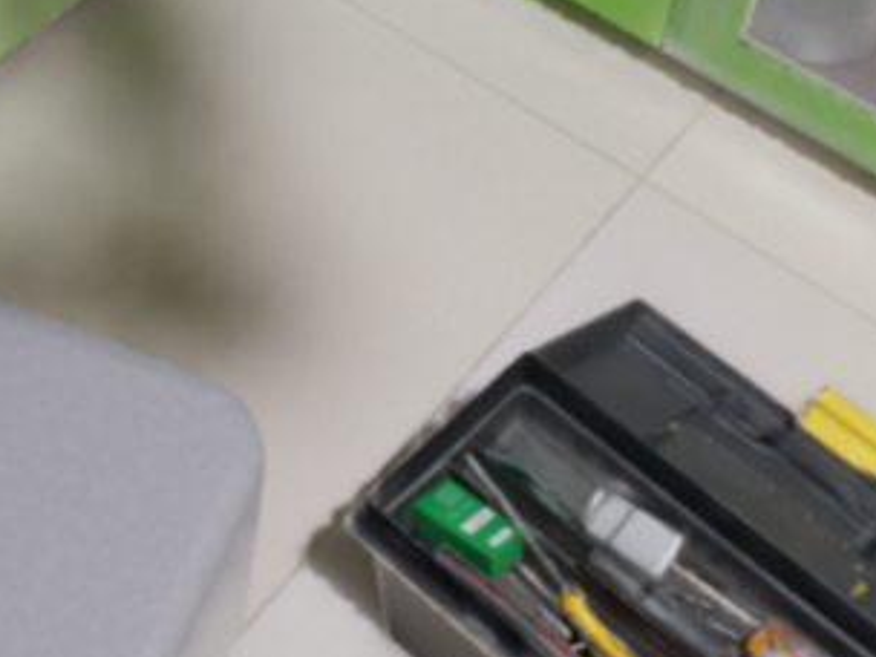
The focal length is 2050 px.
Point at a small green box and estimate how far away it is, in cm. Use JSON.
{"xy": [491, 551], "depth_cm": 138.4}
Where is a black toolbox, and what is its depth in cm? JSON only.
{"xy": [667, 399], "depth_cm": 158.2}
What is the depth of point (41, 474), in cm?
124.3
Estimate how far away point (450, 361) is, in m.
1.632
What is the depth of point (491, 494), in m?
1.457
